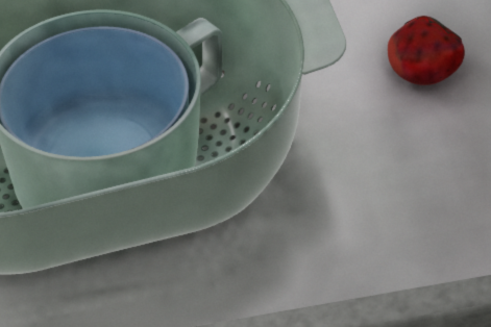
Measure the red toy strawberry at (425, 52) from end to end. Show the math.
Physical span ~ 4.3 cm
Endpoints: (400, 27), (449, 76)
Span in the image = sqrt((449 - 400)**2 + (76 - 27)**2) = 69 px
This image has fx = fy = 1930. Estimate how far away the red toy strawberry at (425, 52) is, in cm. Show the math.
Distance from the camera = focal length * physical span / span in the image = 1930 * 4.3 / 69 = 120.3 cm
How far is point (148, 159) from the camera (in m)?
1.09
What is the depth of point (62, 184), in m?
1.10
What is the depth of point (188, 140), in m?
1.12
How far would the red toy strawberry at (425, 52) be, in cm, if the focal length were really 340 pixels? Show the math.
Distance from the camera = focal length * physical span / span in the image = 340 * 4.3 / 69 = 21.2 cm
